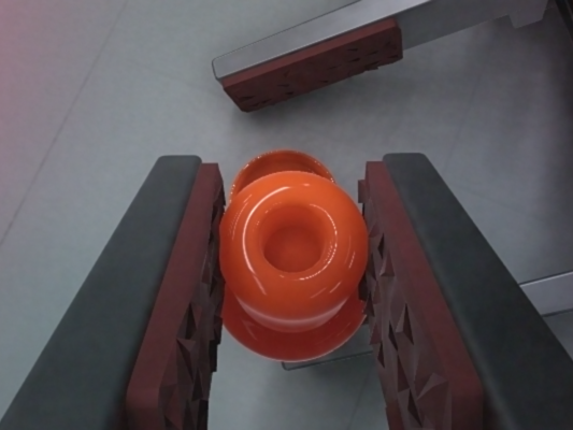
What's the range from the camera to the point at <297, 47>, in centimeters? 12.4 cm
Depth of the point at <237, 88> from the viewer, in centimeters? 12.9 cm
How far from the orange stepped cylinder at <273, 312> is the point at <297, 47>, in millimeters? 76 mm
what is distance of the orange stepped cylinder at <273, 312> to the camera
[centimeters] 6.4 cm
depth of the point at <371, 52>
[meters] 0.128 m
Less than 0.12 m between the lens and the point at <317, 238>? yes
